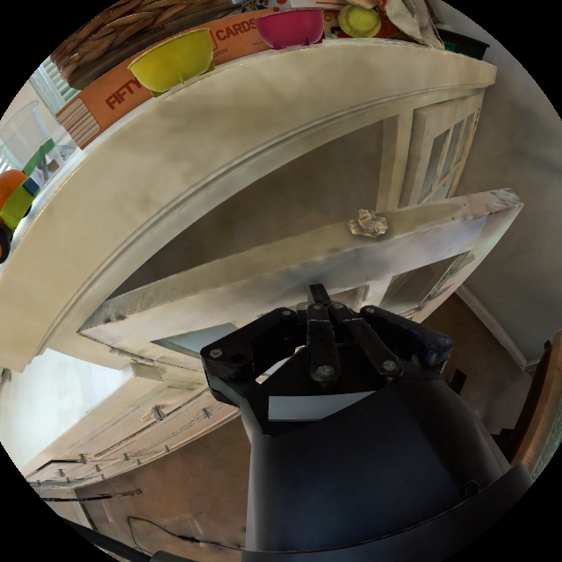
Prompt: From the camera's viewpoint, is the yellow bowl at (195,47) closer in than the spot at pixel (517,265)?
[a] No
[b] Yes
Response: b

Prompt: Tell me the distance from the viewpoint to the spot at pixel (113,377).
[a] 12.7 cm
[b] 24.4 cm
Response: b

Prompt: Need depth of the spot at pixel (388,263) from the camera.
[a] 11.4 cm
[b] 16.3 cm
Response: b

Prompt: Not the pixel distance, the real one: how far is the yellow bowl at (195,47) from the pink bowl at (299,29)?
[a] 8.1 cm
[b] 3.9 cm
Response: a

